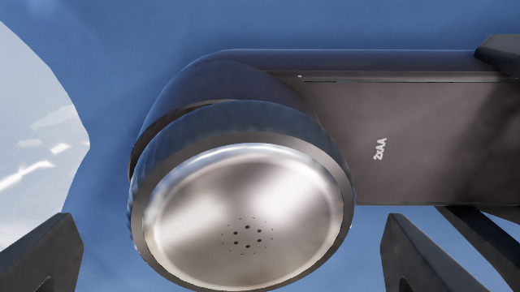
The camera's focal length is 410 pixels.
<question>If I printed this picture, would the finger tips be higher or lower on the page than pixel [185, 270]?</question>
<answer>The finger tips are higher in the picture.</answer>
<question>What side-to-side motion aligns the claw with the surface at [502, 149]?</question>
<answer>Should be 3.3 in to the right.</answer>
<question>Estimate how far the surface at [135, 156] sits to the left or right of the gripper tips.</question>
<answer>1.0 in to the left to line up with the surface at [135, 156].</answer>
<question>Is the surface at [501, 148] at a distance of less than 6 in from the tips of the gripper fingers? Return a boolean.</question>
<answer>True</answer>
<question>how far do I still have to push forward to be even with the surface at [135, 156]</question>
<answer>Close to 0.5 in.</answer>
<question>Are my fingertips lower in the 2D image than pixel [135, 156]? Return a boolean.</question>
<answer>True.</answer>
